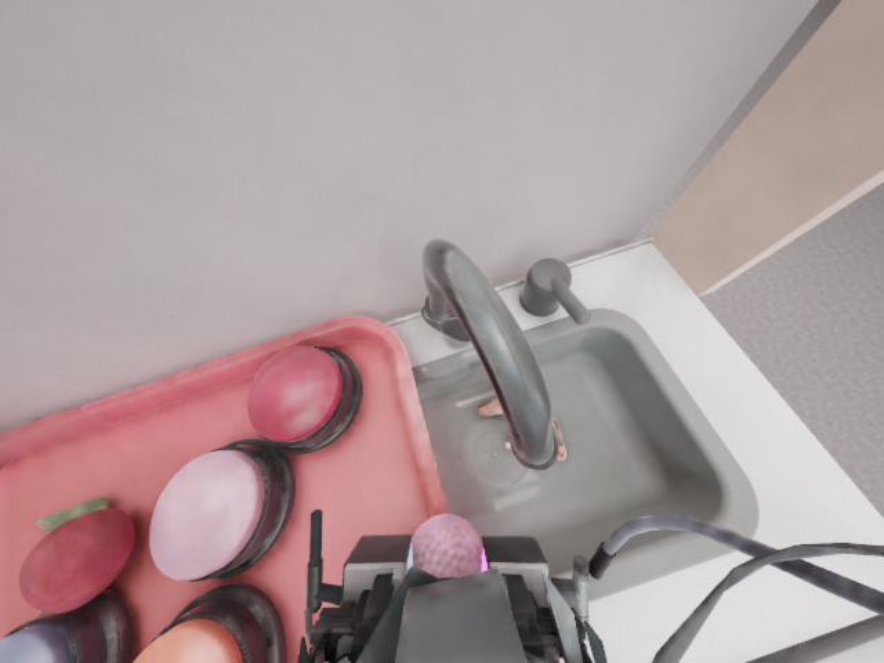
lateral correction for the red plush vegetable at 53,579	left
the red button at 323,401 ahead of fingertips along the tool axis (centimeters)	3.8
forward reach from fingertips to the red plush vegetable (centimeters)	1.8
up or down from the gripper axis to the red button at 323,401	up
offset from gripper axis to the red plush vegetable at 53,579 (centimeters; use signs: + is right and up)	-23.7, -2.8
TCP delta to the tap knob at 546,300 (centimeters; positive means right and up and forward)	+8.5, +15.4, +5.4
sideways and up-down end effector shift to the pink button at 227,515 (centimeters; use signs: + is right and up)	-13.9, +0.5
